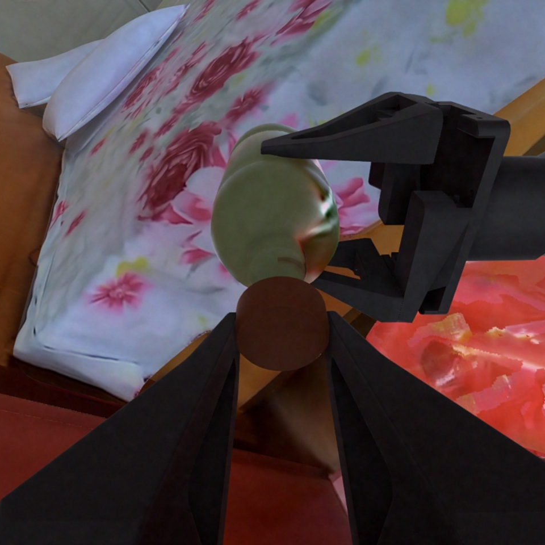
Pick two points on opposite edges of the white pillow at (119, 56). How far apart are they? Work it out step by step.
Actual size ≈ 44.4 cm
Edges: (46, 131), (170, 6)
Size in the image = sqrt((170 - 46)^2 + (131 - 6)^2) = 176 px
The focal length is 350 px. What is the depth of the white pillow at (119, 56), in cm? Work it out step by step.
Depth = focal length * actual size / size in the image = 350 * 44.4 / 176 = 88.3 cm
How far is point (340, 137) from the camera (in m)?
0.154
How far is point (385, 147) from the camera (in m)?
0.148
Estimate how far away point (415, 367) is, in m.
0.355
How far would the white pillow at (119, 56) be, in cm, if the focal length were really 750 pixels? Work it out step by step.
Depth = focal length * actual size / size in the image = 750 * 44.4 / 176 = 189.2 cm
